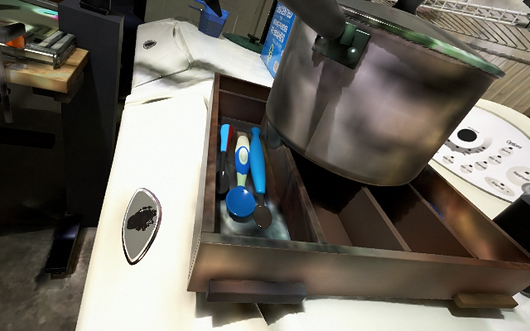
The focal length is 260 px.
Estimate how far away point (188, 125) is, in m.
0.366
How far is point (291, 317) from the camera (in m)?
0.171
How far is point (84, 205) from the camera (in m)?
1.046
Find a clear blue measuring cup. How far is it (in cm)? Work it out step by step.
Pixel: (208, 19)
Opposite edges: (199, 30), (207, 12)
Size in the image = sqrt((207 - 199)**2 + (30 - 12)**2) = 20 px
Actual size ~ 6.6 cm
Depth = focal length * actual size / size in the image = 260 * 6.6 / 20 = 85.8 cm
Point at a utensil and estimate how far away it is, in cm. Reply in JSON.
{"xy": [262, 218], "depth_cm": 19.9}
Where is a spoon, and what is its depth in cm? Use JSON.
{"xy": [224, 178], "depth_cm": 22.3}
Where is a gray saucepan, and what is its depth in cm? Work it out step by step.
Pixel: (351, 69)
Opposite edges: (327, 169), (391, 34)
Size in the image = sqrt((391 - 327)**2 + (169 - 34)**2) = 149 px
Actual size ~ 11.0 cm
Depth = focal length * actual size / size in the image = 260 * 11.0 / 149 = 19.2 cm
